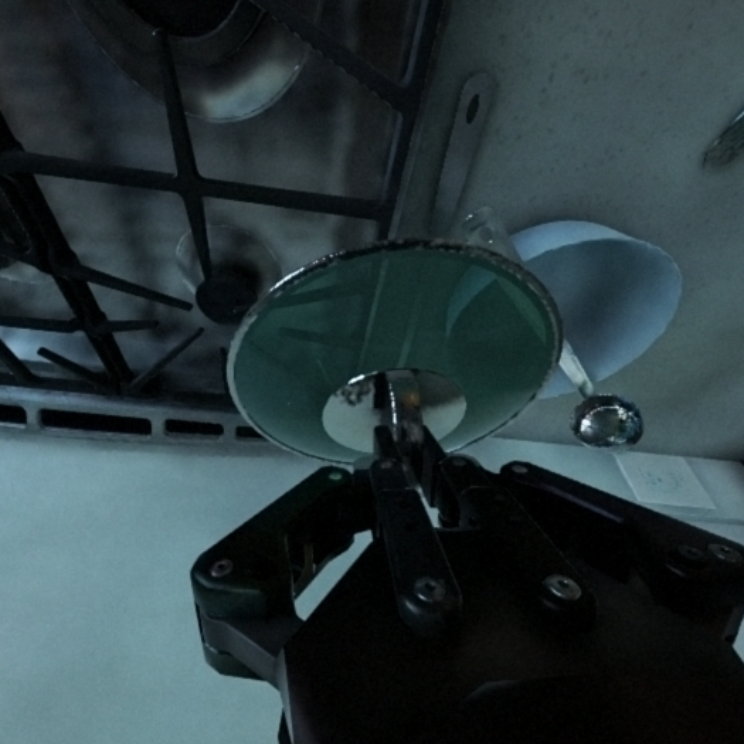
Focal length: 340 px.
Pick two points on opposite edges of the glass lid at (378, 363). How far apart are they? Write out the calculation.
True span ≈ 16.2 cm
Opposite edges: (273, 441), (516, 262)
Span in pixels = sqrt((516 - 273)^2 + (441 - 262)^2) = 302 px
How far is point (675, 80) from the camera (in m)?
0.219
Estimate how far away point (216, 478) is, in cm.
46.4
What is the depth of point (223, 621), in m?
0.075
